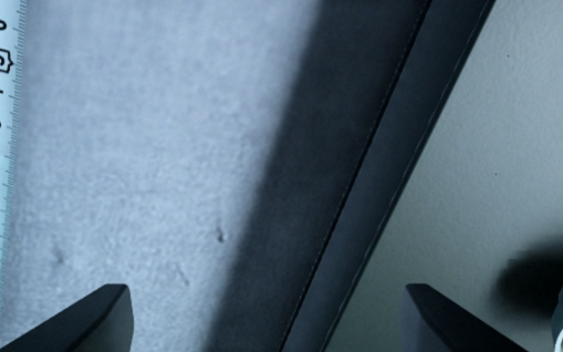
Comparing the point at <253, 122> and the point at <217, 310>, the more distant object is the point at <217, 310>.
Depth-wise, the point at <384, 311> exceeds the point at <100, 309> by four inches.
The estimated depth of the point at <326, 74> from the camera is eight inches.
